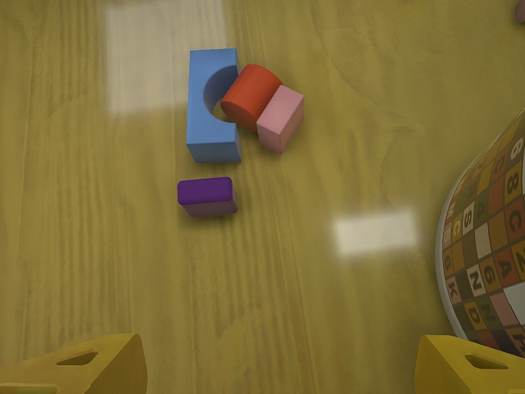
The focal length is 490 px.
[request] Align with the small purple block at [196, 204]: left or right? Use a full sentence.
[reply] With the gripper as reference, the small purple block at [196, 204] sits to the left.
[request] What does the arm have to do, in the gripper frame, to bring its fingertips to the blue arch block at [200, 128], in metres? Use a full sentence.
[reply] The hand-frame displacement from the fingertips to the blue arch block at [200, 128] is 0.043 m left, 0.026 m down and 0.189 m forward.
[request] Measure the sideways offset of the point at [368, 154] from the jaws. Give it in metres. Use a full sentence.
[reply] The lateral move that lines the hand up with the point at [368, 154] is 0.054 m right.
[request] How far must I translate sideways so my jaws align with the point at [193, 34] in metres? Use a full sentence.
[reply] Measured sideways from the fingers, the position of the point at [193, 34] is 0.057 m left.
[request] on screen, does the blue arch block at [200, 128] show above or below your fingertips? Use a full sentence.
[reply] In the image, the blue arch block at [200, 128] is above the fingertips.
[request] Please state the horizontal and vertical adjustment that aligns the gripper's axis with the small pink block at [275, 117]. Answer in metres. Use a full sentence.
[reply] In the tool frame, pointing the fingers straight at the small pink block at [275, 117] calls for a shift of 0.001 m left and 0.021 m down.
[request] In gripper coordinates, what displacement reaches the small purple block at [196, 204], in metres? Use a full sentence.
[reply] In the end effector's own frame, reaching the small purple block at [196, 204] takes a move of 0.043 m left, 0.058 m down and 0.160 m forward.
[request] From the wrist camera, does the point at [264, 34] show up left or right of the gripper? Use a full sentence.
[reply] Horizontally, the point at [264, 34] is offset from the gripper to the left.
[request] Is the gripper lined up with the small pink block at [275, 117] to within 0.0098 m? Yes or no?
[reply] no
